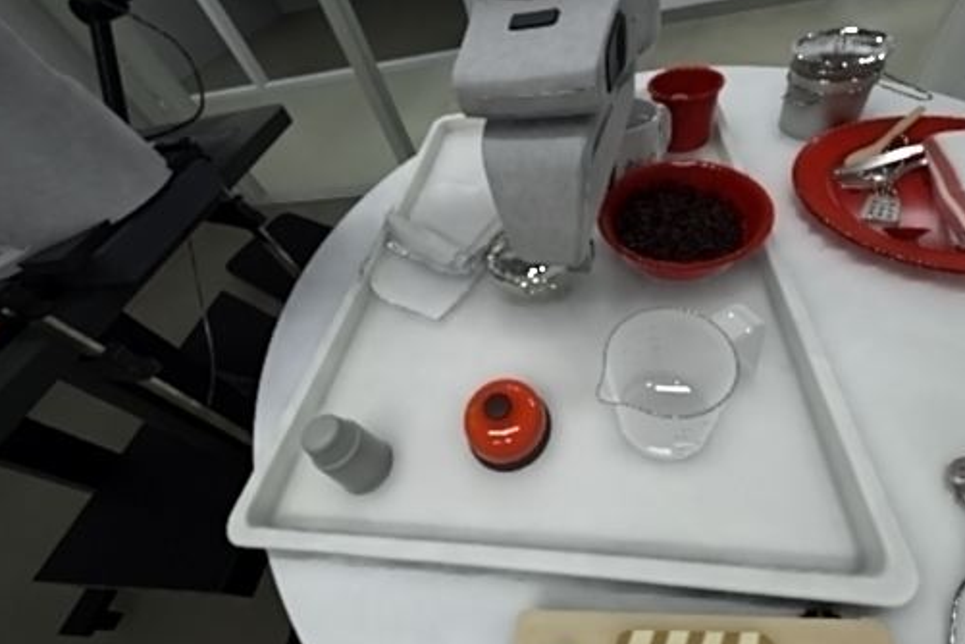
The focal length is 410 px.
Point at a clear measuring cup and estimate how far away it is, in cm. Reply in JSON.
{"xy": [678, 373], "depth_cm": 33.2}
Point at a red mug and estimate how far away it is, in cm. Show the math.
Pixel: (686, 118)
Endpoints: (681, 67), (704, 146)
Size in the image = √((704 − 681)² + (146 − 67)²) = 82 px
Real size ≈ 10.9 cm
Distance from the camera = focal length × real size ÷ size in the image = 410 × 10.9 ÷ 82 = 54.5 cm
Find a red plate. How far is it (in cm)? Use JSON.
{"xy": [915, 209], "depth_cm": 42.1}
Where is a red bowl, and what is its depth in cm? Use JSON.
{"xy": [707, 178], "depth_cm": 44.2}
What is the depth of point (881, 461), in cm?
28.4
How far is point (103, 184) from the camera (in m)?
0.336
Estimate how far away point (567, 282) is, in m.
0.425
